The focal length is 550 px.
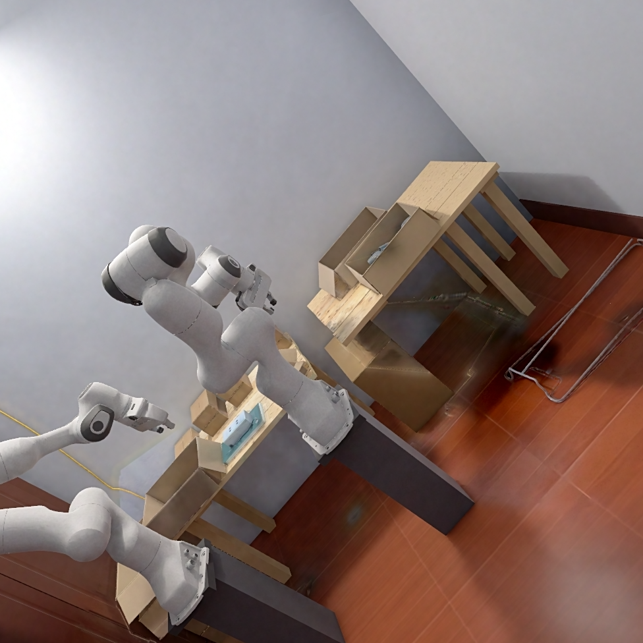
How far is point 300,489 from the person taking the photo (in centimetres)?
250.8

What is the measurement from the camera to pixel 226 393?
2.14 m

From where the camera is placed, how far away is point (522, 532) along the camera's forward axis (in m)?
1.57

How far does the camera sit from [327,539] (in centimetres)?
216.4

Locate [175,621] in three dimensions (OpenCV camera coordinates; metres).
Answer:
(-0.395, 0.812, 1.499)

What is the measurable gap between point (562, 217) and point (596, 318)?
570 millimetres

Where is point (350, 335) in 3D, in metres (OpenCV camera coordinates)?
(0.098, 0.047, 1.835)

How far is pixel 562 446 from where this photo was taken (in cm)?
164.4

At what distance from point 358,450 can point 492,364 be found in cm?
76.9

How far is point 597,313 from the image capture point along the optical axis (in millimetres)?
1856

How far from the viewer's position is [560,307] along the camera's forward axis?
199.7 cm

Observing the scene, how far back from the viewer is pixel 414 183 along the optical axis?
87.86 inches

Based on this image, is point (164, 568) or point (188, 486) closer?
point (164, 568)

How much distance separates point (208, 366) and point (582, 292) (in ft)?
4.47

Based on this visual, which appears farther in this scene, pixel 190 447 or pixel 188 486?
pixel 190 447

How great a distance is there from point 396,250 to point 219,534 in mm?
1229

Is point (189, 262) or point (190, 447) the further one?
point (190, 447)
